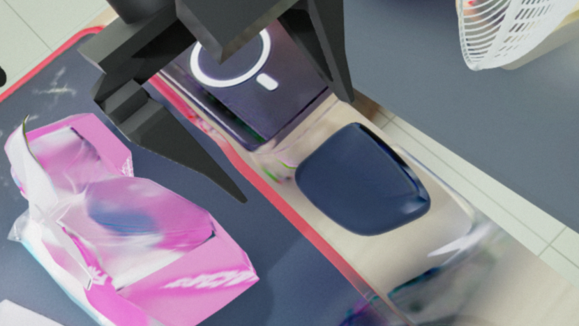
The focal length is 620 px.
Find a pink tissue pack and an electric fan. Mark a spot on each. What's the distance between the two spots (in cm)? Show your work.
Pink tissue pack: pixel (151, 233), depth ~ 29.8 cm
Electric fan: pixel (497, 14), depth ~ 54.8 cm
Gap across the image ~ 29.1 cm
Depth gap = 54.8 - 29.8 = 25.0 cm
Straight-line distance = sqrt(gap across the image**2 + depth gap**2) = sqrt(29.1**2 + 25.0**2) = 38.4 cm
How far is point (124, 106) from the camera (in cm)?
27.1
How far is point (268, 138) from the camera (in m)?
0.387
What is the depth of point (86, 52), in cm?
27.6
